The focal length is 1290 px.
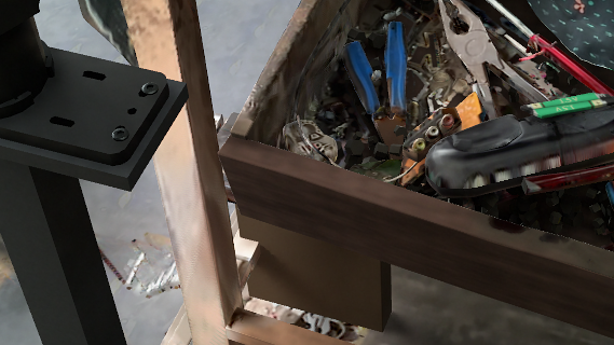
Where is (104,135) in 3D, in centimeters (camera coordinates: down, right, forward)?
(-2.1, -11.5, 73.2)

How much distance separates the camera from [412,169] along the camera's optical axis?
926mm

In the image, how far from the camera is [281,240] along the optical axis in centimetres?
169.4

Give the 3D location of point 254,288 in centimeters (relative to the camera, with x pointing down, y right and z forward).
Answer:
(16.2, -7.4, 180.0)

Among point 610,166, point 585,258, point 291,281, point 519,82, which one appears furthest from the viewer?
point 291,281

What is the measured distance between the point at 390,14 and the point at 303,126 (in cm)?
15.1

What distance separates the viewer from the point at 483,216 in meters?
0.865

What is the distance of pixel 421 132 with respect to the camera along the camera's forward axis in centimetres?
92.2

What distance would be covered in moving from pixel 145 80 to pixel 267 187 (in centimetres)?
20.0

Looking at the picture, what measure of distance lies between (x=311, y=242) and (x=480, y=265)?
2.583ft

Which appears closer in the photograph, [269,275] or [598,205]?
[598,205]

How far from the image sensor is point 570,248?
84.3 centimetres

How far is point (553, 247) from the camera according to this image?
0.845 meters

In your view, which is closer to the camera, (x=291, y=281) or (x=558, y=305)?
(x=558, y=305)

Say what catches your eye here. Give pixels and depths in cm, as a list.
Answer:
- blue handled side cutters (396,57): 101.9 cm
- dark gray plastic housing (597,136): 88.6 cm
- gray pliers (475,50): 100.1 cm

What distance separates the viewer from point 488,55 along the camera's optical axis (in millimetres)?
995

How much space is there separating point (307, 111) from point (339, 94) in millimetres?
32

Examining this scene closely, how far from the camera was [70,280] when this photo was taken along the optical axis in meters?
0.877
